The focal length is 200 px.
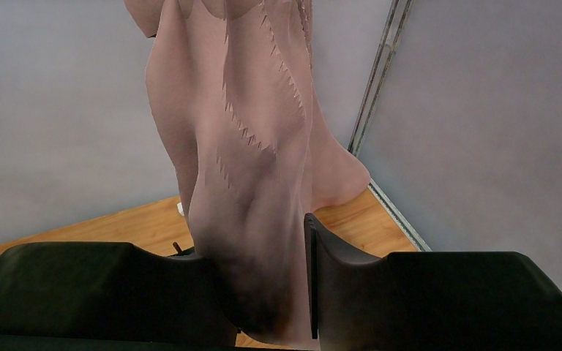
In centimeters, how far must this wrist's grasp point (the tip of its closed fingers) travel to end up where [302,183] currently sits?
12.3

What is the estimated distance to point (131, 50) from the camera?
31.0cm

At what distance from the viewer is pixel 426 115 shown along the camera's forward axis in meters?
0.409

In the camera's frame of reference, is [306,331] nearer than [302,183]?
Yes

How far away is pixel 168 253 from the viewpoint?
0.442 m

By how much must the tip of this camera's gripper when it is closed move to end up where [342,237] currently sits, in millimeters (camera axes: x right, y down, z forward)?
(139, 114, 314)

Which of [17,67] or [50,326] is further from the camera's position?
[17,67]

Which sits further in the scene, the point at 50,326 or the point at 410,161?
the point at 410,161

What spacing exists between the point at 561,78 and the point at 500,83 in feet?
0.186

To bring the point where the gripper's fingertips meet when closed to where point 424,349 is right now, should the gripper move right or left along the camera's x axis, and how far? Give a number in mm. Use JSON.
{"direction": "right", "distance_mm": 17}

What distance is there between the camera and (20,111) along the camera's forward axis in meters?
0.319

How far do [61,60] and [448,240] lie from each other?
0.759 meters

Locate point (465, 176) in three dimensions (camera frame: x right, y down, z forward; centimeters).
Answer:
(33.6, 0.2, 36.7)

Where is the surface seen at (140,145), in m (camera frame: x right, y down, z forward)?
(-0.296, -0.062, 0.424)

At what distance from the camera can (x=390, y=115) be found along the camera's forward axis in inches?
19.60

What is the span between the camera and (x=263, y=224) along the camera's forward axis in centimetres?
6.6

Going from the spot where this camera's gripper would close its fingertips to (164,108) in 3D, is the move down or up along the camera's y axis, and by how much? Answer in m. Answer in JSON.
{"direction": "up", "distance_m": 0.042}

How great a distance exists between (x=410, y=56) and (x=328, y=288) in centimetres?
50.1

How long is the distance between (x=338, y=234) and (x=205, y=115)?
0.459m

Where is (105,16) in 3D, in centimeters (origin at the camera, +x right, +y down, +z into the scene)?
(-24.0, -21.8, 27.6)

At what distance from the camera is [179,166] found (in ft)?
0.198

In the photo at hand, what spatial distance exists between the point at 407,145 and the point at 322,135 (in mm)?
246

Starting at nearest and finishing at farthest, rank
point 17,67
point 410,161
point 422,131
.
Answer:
1. point 17,67
2. point 422,131
3. point 410,161

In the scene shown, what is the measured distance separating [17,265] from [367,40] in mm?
539

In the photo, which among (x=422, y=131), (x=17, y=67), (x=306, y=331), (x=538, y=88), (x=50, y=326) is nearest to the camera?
(x=50, y=326)

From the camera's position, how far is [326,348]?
0.270 feet

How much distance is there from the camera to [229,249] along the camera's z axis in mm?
63
